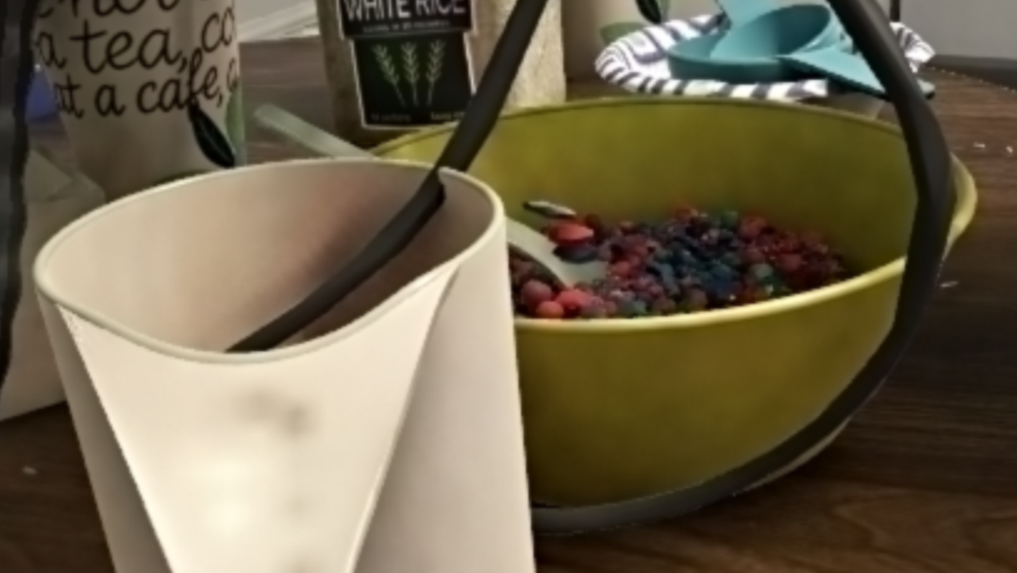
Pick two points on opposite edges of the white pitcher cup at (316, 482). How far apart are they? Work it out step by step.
Physical size ≈ 7.4 cm
Endpoints: (107, 541), (520, 425)
Apparent size = √((520 - 107)² + (541 - 425)²) = 429 px
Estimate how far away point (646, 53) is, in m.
0.64
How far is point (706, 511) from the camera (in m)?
0.34
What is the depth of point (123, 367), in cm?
19.9
